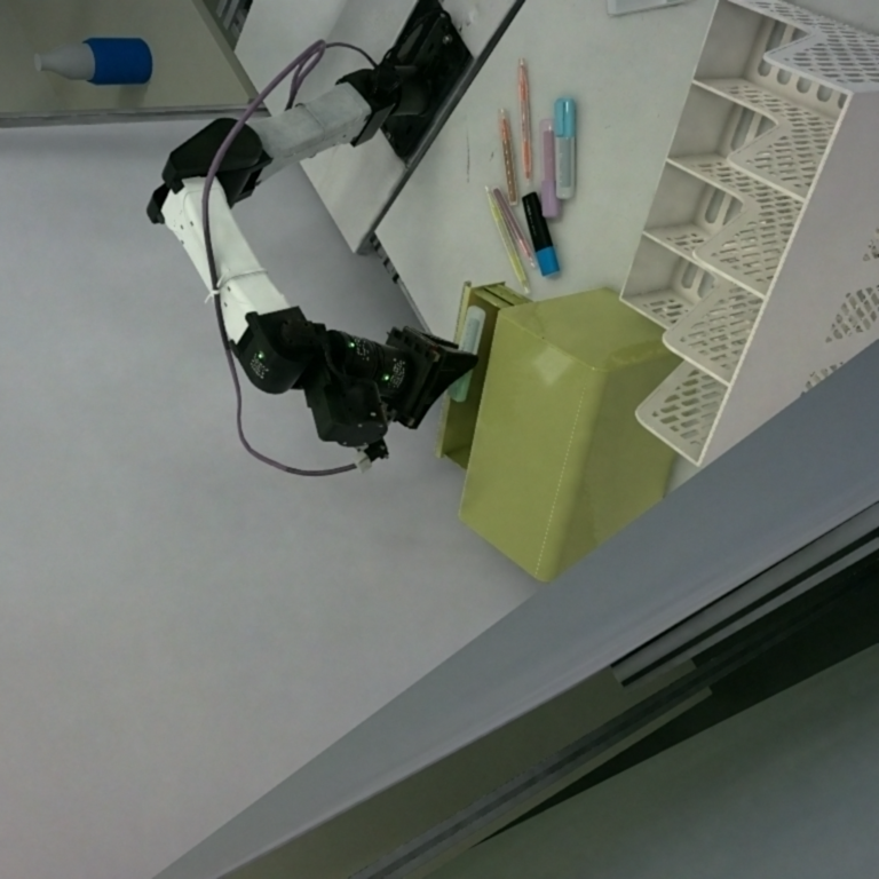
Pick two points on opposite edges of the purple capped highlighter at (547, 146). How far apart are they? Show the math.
Physical size ≈ 7.3 cm
Endpoints: (547, 119), (547, 180)
Apparent size = 180 − 119 = 61 px
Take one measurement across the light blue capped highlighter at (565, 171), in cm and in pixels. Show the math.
Physical size ≈ 7.3 cm
Endpoints: (565, 137), (565, 198)
Apparent size = 198 − 137 = 61 px
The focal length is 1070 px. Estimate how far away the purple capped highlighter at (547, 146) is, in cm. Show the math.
Distance from the camera = focal length × physical size / apparent size = 1070 × 7.3 / 61 = 128.0 cm
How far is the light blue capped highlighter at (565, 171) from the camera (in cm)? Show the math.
Distance from the camera = focal length × physical size / apparent size = 1070 × 7.3 / 61 = 128.0 cm
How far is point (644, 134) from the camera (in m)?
1.226
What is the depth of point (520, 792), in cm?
135.1
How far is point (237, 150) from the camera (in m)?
1.183
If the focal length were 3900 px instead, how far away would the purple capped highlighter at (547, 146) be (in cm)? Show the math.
Distance from the camera = focal length × physical size / apparent size = 3900 × 7.3 / 61 = 466.7 cm
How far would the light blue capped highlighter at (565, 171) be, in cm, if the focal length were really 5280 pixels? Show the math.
Distance from the camera = focal length × physical size / apparent size = 5280 × 7.3 / 61 = 631.9 cm
